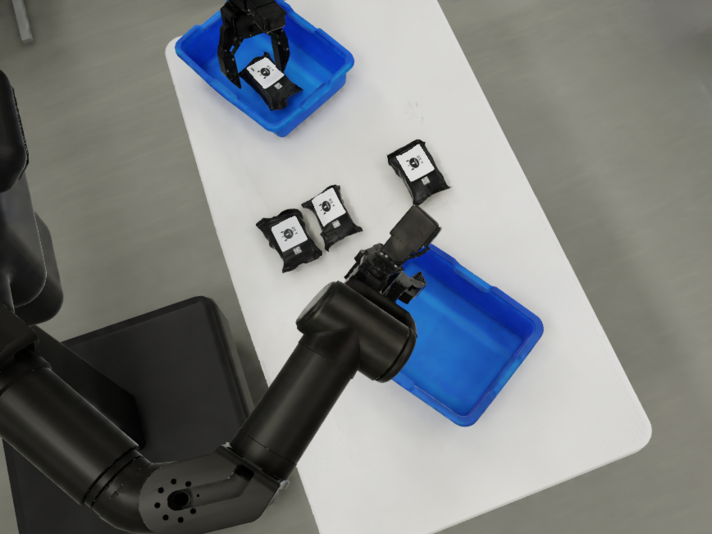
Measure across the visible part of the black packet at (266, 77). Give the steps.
Actual size: about 11.0 cm
Edges: (251, 61), (286, 99)
Size in the image = sqrt((286 - 251)^2 + (99 - 61)^2) = 52 px
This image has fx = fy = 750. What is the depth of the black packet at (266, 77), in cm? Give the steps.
Depth = focal length * actual size / size in the image = 750 * 11.0 / 52 = 158.7 cm
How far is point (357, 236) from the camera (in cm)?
145.6
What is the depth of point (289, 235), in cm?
142.3
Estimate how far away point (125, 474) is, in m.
0.799
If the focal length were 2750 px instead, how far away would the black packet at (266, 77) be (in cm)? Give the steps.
Depth = focal length * actual size / size in the image = 2750 * 11.0 / 52 = 581.7 cm
